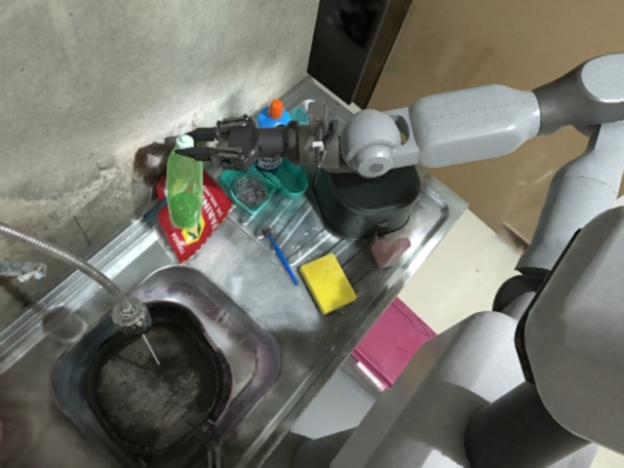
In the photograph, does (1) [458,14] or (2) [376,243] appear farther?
(1) [458,14]

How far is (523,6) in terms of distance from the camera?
1556mm

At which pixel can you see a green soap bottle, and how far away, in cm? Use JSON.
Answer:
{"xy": [187, 183], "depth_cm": 88.0}

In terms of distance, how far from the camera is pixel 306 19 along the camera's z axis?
1152mm

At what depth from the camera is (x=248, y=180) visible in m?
1.163

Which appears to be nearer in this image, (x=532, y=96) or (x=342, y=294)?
(x=532, y=96)

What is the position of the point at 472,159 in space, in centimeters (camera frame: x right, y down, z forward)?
(24.7, -11.5, 79.1)

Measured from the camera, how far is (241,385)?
3.753 feet

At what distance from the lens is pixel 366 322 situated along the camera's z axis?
1.112 meters

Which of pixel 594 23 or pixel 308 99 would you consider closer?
pixel 308 99

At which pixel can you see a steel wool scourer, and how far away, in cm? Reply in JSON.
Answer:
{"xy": [241, 186], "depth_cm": 115.7}

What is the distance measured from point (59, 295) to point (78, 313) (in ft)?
0.163

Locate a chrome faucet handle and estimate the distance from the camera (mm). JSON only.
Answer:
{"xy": [40, 268], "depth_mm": 718}

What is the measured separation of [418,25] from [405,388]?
1.584m

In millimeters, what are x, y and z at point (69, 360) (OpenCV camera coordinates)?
(-485, 253, 1031)

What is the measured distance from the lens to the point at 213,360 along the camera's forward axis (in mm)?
1053

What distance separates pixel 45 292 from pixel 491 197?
68.37 inches

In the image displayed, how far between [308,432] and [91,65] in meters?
1.224

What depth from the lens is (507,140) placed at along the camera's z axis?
29.80 inches

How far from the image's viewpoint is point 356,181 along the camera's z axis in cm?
111.9
